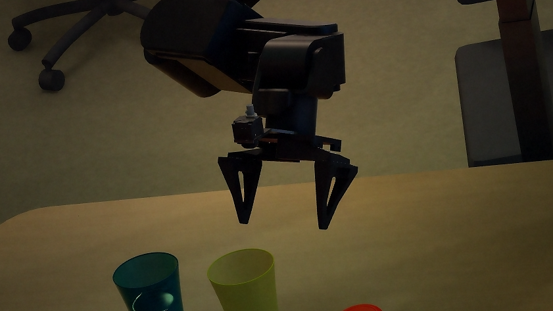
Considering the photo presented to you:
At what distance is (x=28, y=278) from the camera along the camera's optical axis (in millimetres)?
2513

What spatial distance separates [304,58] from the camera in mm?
2044

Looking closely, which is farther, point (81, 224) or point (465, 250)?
point (81, 224)

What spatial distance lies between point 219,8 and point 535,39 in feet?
1.800

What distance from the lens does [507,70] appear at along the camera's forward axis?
258.1 cm

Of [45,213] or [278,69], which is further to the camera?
[45,213]

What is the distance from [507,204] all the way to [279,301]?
33.2cm

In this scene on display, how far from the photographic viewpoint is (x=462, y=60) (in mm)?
3452

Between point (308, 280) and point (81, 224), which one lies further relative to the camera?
point (81, 224)

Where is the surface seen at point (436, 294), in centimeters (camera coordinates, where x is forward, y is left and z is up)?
(225.1, -19.5, -16.9)

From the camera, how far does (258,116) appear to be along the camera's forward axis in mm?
1998

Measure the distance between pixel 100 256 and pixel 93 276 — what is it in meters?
0.051

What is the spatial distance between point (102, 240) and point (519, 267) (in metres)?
0.614

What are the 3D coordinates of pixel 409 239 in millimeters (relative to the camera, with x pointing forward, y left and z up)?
(2384, -171, -108)

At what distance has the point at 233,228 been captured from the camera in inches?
98.95

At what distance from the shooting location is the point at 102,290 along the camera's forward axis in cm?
244.0

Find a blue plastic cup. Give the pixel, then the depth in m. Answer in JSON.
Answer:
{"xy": [144, 300], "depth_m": 2.092}

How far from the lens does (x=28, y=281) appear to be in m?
2.507
